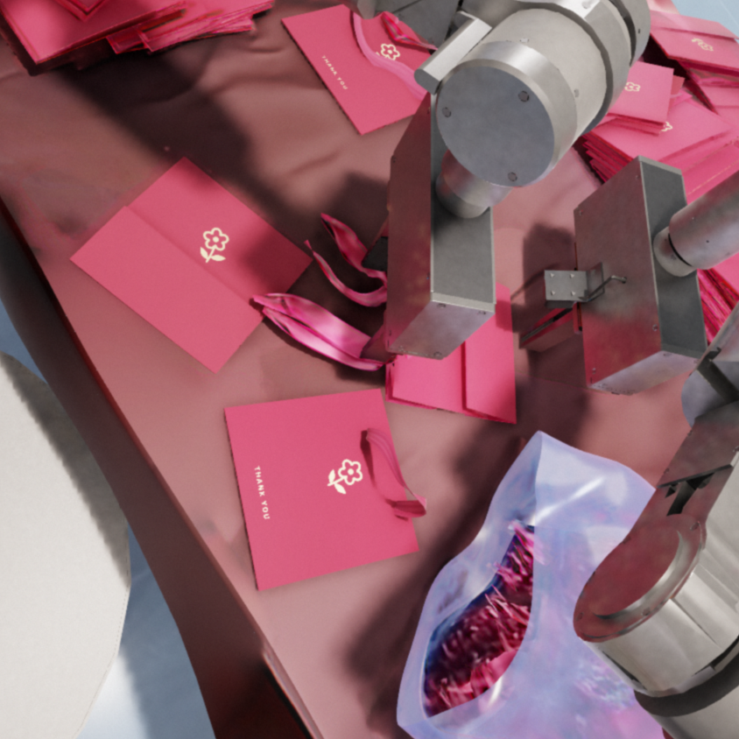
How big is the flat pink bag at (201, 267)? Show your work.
Real size ≈ 13.7 cm
Edges: (124, 206), (263, 317)
Size in pixels = √((263 - 124)² + (317 - 206)²) = 178 px
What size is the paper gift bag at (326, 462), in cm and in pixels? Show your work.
Real size ≈ 13.5 cm
Edges: (314, 396), (346, 569)
Size in pixels = √((346 - 314)² + (569 - 396)²) = 176 px
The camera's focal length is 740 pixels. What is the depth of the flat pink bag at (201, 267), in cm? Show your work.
Depth = focal length × real size / size in pixels = 740 × 13.7 / 178 = 57.0 cm
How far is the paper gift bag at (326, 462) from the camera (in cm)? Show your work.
Depth = focal length × real size / size in pixels = 740 × 13.5 / 176 = 56.8 cm
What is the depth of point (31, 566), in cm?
68.7
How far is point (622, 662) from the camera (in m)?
0.265
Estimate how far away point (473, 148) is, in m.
0.326
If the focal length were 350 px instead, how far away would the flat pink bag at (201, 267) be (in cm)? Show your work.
Depth = focal length × real size / size in pixels = 350 × 13.7 / 178 = 26.9 cm
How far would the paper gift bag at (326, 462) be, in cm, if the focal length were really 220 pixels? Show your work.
Depth = focal length × real size / size in pixels = 220 × 13.5 / 176 = 16.9 cm
